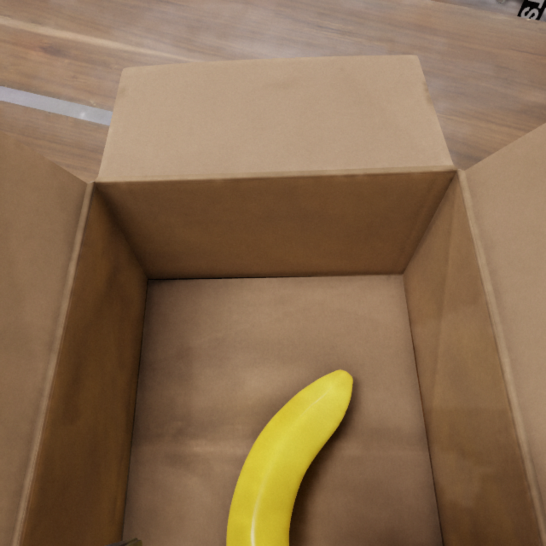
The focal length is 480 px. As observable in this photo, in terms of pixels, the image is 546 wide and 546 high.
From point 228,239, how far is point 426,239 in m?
0.13

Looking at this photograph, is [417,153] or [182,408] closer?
[417,153]

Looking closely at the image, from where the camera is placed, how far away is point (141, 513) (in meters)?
0.31

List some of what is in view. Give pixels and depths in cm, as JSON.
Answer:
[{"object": "yellow banana", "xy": [269, 502], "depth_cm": 27.8}]

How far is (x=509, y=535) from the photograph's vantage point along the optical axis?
21.3 cm

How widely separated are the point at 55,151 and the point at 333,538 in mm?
401

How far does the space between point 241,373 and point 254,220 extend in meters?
0.11

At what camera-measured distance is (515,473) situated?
0.21 meters

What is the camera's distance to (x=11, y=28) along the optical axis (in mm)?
527

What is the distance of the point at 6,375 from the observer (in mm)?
202

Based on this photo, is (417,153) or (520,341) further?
(417,153)

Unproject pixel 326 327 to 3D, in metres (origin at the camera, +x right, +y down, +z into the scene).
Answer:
(0.040, 0.041, 0.361)

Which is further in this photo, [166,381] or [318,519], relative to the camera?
[166,381]

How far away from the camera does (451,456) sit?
0.28m

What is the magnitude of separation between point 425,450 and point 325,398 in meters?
0.08

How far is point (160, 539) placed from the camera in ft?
0.98

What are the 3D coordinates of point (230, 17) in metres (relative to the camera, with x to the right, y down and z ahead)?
(-0.047, -0.285, 0.531)

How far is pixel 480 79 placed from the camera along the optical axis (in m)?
0.48
